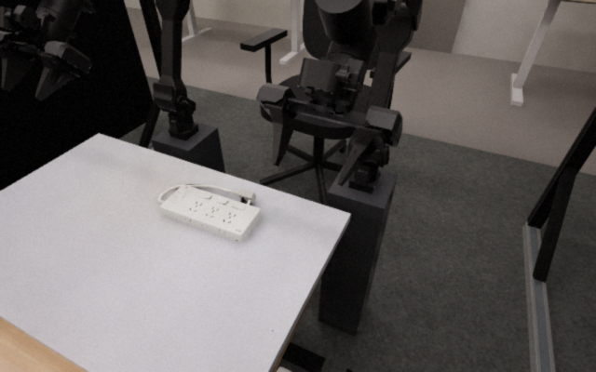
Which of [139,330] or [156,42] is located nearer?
[139,330]

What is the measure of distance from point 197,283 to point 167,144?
0.507 metres

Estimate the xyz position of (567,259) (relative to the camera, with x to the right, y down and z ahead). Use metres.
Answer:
(1.131, 0.311, 1.447)

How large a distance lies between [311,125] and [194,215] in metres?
0.746

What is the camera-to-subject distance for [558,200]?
1.321m

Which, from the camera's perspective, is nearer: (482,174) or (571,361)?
(571,361)

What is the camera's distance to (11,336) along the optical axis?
0.587 meters

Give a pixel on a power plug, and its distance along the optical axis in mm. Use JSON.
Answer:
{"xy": [250, 198], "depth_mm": 778}

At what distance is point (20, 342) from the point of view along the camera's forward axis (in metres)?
0.578

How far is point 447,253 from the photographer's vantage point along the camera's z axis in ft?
4.834

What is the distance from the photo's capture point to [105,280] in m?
0.647

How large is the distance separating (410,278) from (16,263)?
1240mm

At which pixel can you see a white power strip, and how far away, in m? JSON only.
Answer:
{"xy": [228, 218], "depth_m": 0.736}

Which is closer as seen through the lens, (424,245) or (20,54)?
(20,54)

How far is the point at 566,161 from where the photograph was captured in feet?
4.343

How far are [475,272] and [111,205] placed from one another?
133.6 centimetres

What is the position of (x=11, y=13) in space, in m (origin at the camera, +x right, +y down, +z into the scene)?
(-0.450, -0.272, 0.542)

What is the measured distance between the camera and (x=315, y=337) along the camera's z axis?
1194 millimetres

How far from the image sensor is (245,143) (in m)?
2.123
